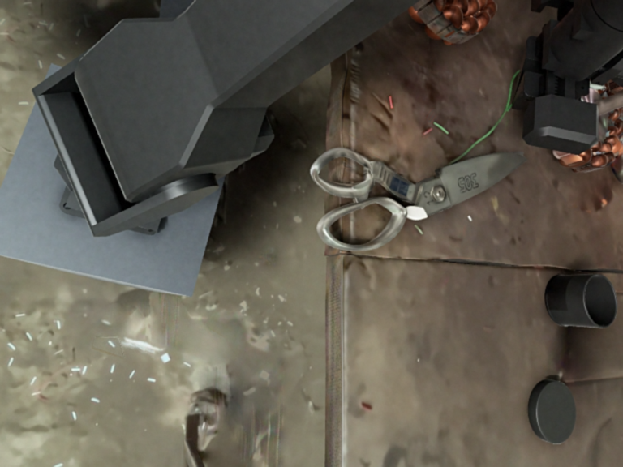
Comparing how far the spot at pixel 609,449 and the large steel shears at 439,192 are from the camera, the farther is the spot at pixel 609,449.
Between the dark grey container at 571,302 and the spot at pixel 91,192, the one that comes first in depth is the spot at pixel 91,192.
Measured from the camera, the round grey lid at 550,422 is 16.6 in away.
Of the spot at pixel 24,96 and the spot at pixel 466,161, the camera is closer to the spot at pixel 466,161.
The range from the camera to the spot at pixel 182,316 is 44.1 in.
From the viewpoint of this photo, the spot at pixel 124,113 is 7.1 in away.
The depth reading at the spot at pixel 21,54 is 41.6 in.
